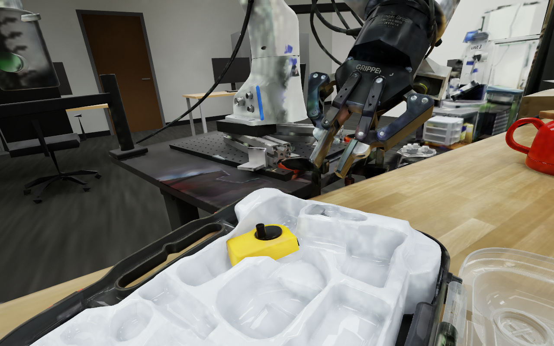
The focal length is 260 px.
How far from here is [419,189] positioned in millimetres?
434

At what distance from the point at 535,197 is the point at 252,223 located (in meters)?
0.42

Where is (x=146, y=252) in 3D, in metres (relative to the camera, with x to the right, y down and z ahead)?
(-0.126, 0.077, 0.255)

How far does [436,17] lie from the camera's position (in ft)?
0.85

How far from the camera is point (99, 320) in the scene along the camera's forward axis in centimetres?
18.2

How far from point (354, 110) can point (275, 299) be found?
0.20 metres

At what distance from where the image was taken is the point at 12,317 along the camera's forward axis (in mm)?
238

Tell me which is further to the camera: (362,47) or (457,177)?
(457,177)

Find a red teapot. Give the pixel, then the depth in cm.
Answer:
(540, 154), 46.5 cm

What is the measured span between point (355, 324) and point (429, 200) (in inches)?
11.50

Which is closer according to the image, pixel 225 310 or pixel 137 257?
pixel 225 310

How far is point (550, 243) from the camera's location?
0.29m

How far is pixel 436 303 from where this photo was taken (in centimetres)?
18.6

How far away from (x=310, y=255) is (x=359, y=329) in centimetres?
6.9

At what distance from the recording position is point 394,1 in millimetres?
257

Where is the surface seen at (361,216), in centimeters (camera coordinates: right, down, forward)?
(8.4, 4.3, 26.3)

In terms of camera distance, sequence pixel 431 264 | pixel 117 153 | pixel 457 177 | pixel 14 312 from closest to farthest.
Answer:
pixel 431 264 → pixel 14 312 → pixel 457 177 → pixel 117 153

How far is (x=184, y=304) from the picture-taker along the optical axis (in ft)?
0.63
